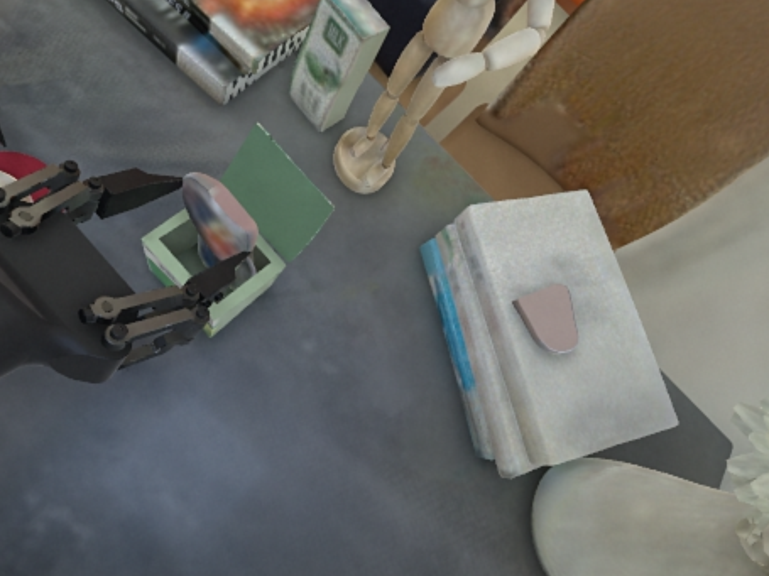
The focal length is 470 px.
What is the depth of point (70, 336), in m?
0.187
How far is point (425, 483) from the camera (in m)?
0.420
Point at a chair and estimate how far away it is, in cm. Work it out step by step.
Position in the image: (688, 48)
Endpoints: (575, 8), (742, 175)
Size in pixels = √((742 - 575)² + (175 - 8)²) = 236 px
Actual size ≈ 40.3 cm
Depth = focal length · actual size / size in pixels = 470 · 40.3 / 236 = 80.3 cm
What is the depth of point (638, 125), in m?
0.864
